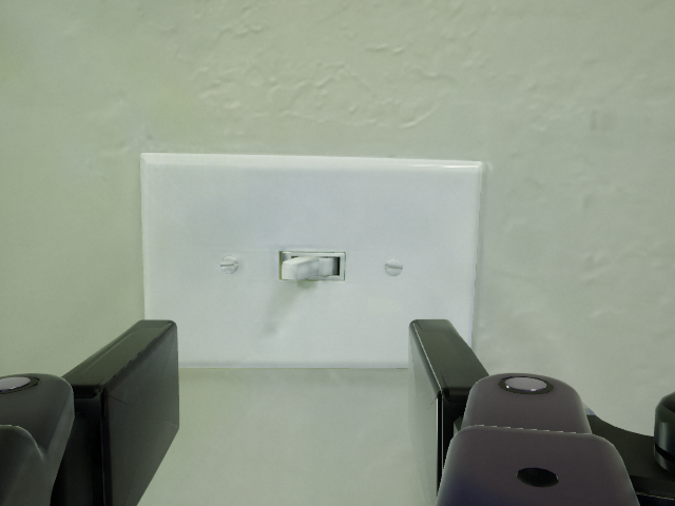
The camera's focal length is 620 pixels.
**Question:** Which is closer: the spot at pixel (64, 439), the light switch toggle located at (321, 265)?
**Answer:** The closer one is the spot at pixel (64, 439).

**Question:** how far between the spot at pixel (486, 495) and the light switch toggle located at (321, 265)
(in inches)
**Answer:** It's about 7.6 inches.

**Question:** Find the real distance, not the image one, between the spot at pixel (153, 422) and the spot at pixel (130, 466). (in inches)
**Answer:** I get 0.4 inches.

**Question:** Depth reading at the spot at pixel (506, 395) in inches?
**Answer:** Around 2.5 inches.

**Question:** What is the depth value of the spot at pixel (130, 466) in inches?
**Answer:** Roughly 3.3 inches.

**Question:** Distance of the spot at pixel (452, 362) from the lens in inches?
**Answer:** It's 3.4 inches away.

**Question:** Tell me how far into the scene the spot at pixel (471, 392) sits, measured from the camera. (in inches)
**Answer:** 2.6 inches or so.

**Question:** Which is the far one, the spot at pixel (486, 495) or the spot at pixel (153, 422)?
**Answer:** The spot at pixel (153, 422) is more distant.

